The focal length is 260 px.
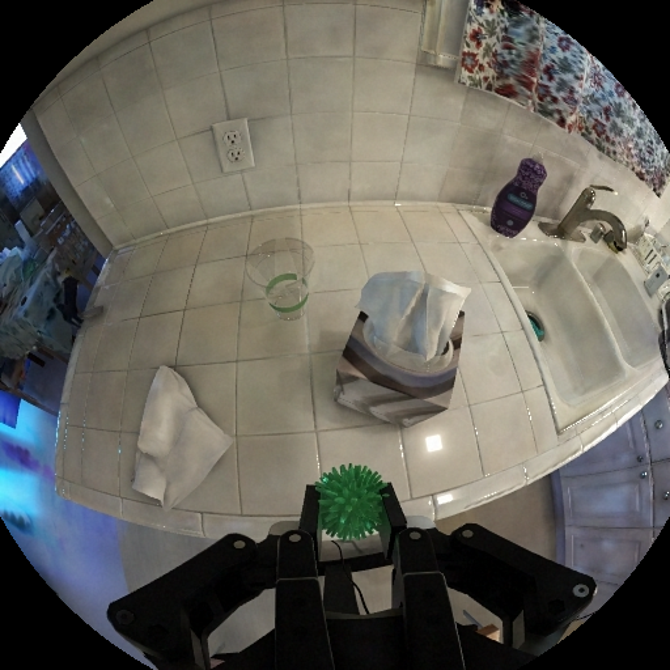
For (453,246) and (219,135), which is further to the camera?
(453,246)

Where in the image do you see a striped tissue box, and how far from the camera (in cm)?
[410,391], 22.3 cm

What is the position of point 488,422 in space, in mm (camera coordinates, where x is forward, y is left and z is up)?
(330, -229, -130)

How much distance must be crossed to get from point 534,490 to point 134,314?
6.066ft

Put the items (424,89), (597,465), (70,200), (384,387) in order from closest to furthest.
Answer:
(384,387)
(424,89)
(70,200)
(597,465)

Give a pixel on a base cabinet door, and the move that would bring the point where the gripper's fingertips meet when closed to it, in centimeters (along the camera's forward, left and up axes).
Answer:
(579, 503), offset (59.8, -123.4, -77.3)

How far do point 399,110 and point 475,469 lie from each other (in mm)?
617

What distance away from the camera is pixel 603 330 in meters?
0.445

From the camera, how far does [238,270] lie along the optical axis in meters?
0.462

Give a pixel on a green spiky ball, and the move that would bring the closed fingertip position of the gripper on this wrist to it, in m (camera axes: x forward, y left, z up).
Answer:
(352, 518), offset (-0.021, 0.000, 0.003)

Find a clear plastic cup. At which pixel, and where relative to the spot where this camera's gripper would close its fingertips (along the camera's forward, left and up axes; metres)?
(276, 262), offset (0.261, 0.095, 0.191)

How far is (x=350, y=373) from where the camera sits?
232 millimetres

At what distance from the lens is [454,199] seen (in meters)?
0.552

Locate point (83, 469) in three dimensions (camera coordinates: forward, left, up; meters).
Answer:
(0.269, 0.453, -0.241)

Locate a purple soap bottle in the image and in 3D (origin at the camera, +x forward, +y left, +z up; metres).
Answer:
(507, 210), at (0.470, -0.400, 0.290)

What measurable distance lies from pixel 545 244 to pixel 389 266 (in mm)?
523

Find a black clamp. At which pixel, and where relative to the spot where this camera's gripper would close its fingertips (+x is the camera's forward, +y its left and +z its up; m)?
[70, 291], offset (0.249, 0.597, 0.180)

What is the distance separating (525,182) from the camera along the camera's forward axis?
392 millimetres

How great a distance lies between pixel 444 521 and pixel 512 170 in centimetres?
139.9

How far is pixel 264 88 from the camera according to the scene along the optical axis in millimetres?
295

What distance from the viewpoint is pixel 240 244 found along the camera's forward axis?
496mm

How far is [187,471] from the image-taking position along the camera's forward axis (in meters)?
0.292

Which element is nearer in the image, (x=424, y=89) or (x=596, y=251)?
(x=424, y=89)
